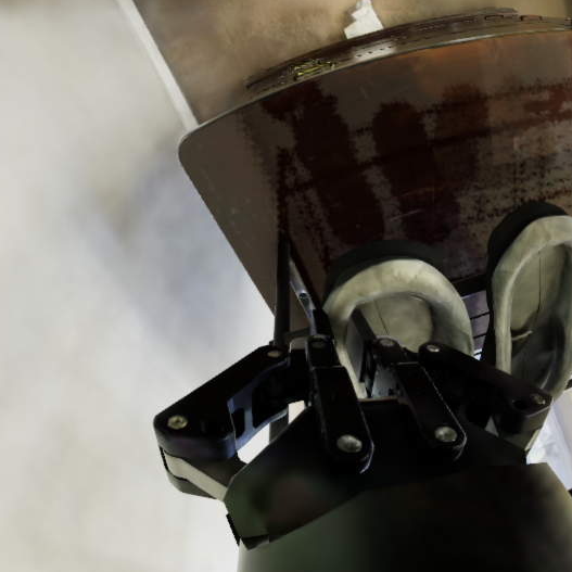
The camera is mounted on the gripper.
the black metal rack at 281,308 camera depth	11.5 in.
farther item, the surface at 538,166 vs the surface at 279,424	The surface at 538,166.
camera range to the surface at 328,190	13.2 in.
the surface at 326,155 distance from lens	12.3 in.
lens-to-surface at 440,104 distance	10.6 in.
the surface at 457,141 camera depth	11.6 in.
